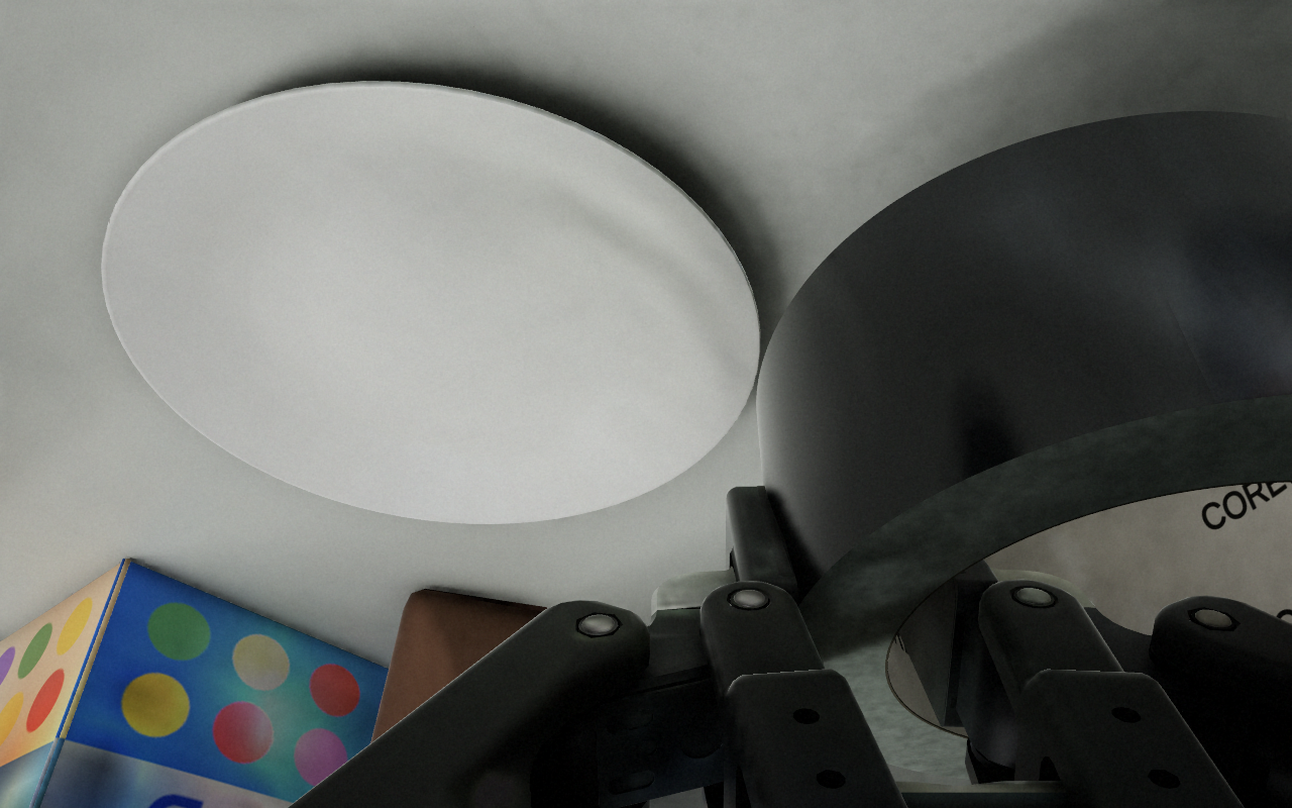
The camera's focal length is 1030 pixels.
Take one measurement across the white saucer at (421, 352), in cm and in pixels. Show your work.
True size: about 14.0 cm
Edges: (107, 227), (755, 377)
Size in the image = sqrt((755 - 107)^2 + (377 - 227)^2) = 665 px
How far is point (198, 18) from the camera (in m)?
0.19
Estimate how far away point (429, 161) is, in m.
0.20
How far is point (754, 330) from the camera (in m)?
0.23
